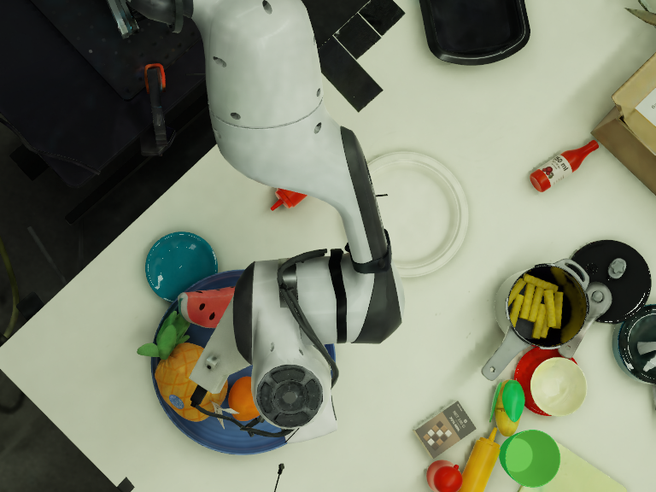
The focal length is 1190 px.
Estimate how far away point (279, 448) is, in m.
1.641
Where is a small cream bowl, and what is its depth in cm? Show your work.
Position in the image: (554, 384)
Endpoints: (538, 366), (579, 407)
Apparent size = √((579 - 538)² + (407 - 366)²) = 58 px
Actual size ≈ 8.0 cm
Depth = focal length · actual size / apparent size = 1190 · 8.0 / 58 = 164.1 cm
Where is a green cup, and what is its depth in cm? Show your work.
Position in the image: (534, 452)
Endpoints: (510, 436), (552, 478)
Apparent size = √((552 - 510)² + (478 - 436)²) = 59 px
Actual size ≈ 8.0 cm
Depth = focal length · actual size / apparent size = 1190 · 8.0 / 59 = 161.4 cm
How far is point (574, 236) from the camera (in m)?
1.730
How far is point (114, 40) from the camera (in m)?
1.707
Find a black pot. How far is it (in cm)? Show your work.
Position in the image: (580, 304)
Endpoints: (510, 276), (547, 349)
Apparent size = √((547 - 510)² + (349 - 276)²) = 82 px
Actual size ≈ 11.4 cm
Depth = focal length · actual size / apparent size = 1190 · 11.4 / 82 = 165.4 cm
